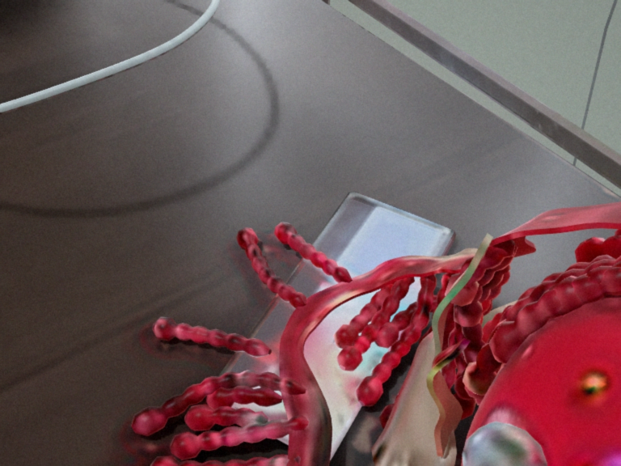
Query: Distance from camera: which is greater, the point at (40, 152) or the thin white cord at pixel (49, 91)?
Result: point at (40, 152)
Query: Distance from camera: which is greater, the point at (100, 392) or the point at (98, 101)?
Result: point at (98, 101)
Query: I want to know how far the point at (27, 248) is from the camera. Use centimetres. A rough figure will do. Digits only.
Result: 21
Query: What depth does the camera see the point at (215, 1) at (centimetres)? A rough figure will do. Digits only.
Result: 23
